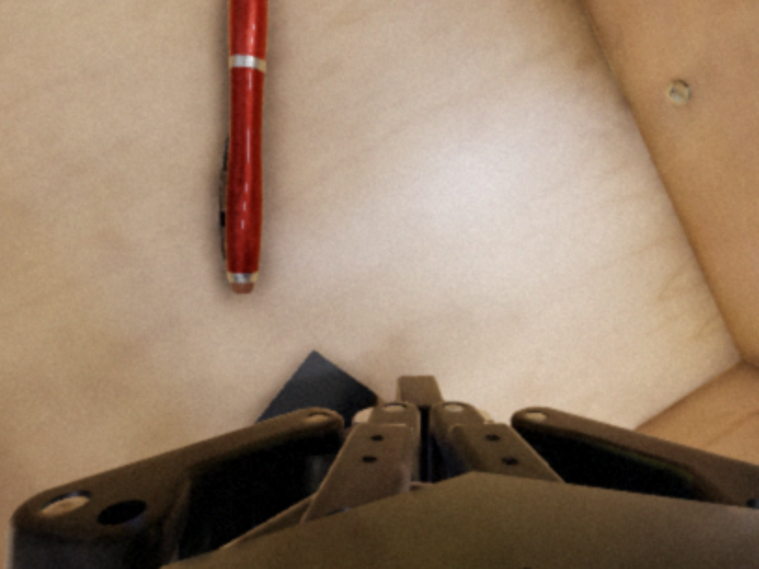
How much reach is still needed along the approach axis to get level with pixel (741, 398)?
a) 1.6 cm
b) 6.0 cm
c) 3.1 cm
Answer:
c
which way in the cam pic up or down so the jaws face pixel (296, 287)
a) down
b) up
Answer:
b
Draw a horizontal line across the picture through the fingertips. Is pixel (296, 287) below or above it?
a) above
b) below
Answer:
a
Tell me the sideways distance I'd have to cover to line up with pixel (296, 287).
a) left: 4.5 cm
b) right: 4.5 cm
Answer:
a
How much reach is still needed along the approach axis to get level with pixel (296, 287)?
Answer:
1.5 cm
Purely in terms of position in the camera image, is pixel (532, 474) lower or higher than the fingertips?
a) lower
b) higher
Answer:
a
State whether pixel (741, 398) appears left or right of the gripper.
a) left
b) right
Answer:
b
